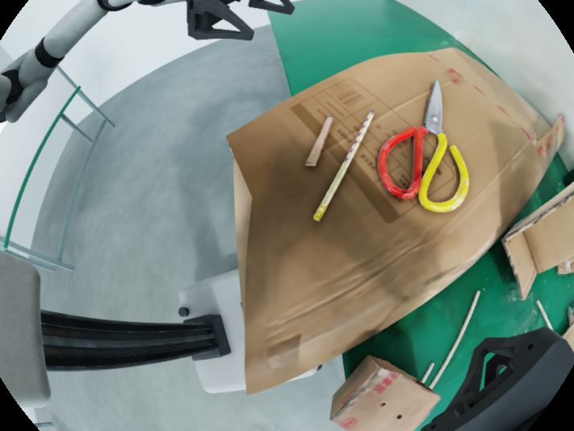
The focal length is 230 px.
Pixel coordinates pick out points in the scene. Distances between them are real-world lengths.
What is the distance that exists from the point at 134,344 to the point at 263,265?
0.373 metres

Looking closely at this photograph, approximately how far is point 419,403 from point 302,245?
0.202 metres

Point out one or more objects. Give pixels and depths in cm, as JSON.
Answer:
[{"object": "scissors", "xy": [433, 123], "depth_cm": 24.4}, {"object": "short flat strip", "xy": [328, 124], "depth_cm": 28.9}, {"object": "open brown cardboard box", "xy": [524, 249], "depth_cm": 18.7}, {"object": "thin spotted stick", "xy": [356, 144], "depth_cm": 26.4}, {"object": "small brown cardboard box", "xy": [389, 412], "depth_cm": 13.1}]

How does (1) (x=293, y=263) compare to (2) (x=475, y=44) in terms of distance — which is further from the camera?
(2) (x=475, y=44)

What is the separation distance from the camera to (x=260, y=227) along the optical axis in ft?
0.848

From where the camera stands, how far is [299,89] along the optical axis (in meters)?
0.407

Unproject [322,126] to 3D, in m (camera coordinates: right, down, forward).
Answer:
(0.050, -0.125, 0.299)

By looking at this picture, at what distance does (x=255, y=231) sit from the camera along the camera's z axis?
25.8 cm

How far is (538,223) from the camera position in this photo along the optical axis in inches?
6.83

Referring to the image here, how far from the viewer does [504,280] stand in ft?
0.653

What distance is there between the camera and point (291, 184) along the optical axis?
274 millimetres

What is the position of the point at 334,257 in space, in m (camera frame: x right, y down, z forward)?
(0.049, 0.044, 0.227)

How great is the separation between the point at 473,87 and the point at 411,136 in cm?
21.4

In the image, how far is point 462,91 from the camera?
0.860 feet

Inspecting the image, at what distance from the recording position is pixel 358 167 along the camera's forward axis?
0.848 ft

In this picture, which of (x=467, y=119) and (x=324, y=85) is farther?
(x=324, y=85)

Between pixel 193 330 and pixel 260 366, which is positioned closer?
pixel 260 366

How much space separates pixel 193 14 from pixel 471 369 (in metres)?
0.396
